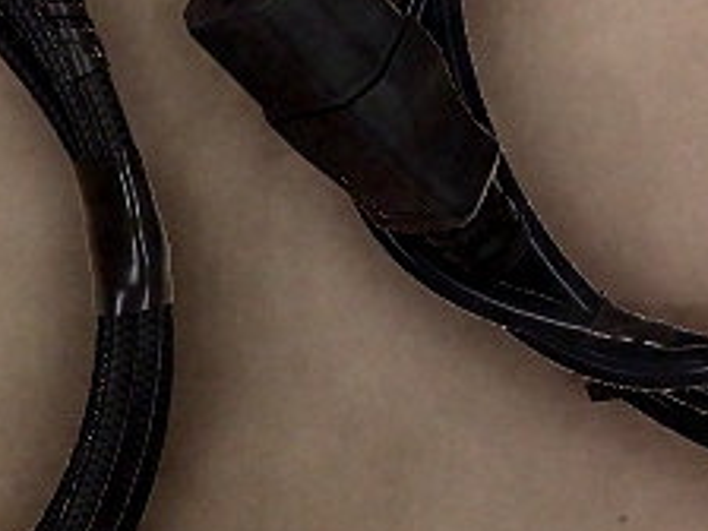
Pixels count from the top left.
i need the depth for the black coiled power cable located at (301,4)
188 millimetres
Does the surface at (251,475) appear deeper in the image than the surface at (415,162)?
yep
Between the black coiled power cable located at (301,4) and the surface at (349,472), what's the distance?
88 millimetres
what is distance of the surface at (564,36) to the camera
242 millimetres
